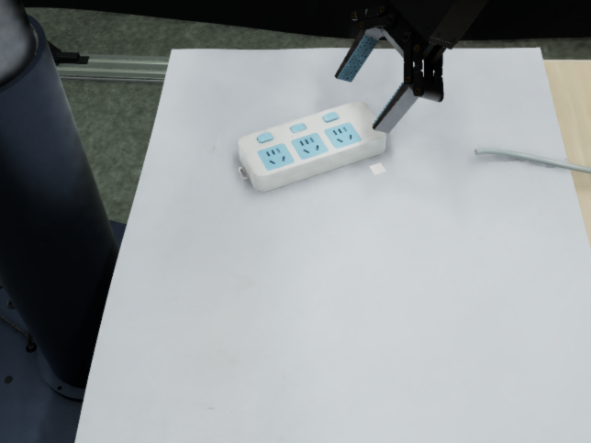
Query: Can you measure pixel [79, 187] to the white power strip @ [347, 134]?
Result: 0.31m
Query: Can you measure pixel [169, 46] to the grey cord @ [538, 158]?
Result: 1.41m
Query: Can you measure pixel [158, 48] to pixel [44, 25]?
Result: 0.38m
